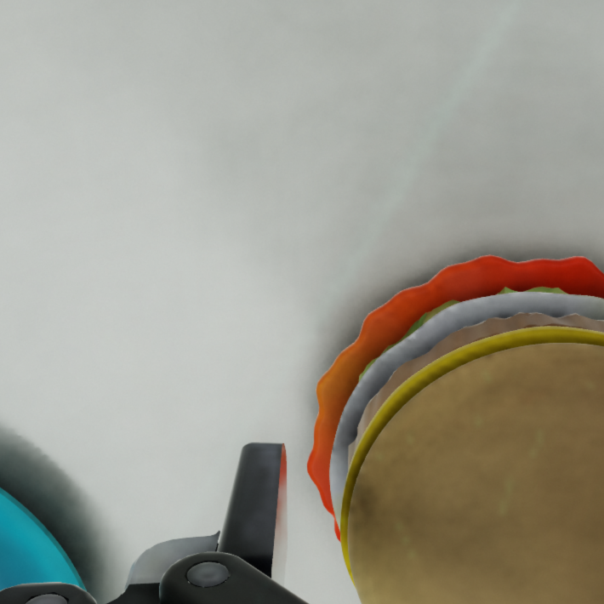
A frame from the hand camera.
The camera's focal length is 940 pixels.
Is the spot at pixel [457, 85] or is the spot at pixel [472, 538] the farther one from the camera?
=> the spot at pixel [457, 85]
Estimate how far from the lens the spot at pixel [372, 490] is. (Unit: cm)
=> 14.6 centimeters
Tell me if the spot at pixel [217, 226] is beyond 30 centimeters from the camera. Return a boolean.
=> false
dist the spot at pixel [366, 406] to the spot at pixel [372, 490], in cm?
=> 2.6 centimeters
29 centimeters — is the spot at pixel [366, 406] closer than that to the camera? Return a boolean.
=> true
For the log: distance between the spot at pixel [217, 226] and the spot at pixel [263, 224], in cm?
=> 0.9 centimeters
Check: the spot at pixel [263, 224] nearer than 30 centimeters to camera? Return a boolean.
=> true
